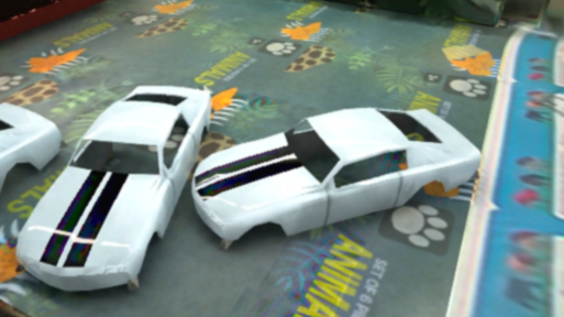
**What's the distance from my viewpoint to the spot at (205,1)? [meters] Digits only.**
0.453

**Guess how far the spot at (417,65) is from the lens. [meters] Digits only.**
0.335

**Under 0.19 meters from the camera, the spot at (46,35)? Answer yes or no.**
No.

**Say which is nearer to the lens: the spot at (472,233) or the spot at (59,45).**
spot at (472,233)

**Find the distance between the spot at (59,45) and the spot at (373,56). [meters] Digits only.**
0.251

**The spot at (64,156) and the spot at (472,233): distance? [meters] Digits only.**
0.203

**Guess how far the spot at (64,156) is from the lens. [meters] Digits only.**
0.232

